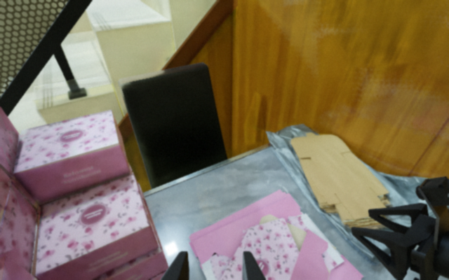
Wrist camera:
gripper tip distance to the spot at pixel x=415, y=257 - 0.304 m
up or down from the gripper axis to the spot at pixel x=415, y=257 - down
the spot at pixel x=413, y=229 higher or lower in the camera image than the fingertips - higher
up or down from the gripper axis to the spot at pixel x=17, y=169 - down
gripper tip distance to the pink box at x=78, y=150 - 0.348 m
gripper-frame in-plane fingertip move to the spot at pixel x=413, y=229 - 0.249 m to the right, then 0.143 m down
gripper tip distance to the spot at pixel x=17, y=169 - 0.376 m
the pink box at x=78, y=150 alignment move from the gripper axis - 0.222 m to the left, then 0.076 m down
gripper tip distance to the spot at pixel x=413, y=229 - 0.331 m
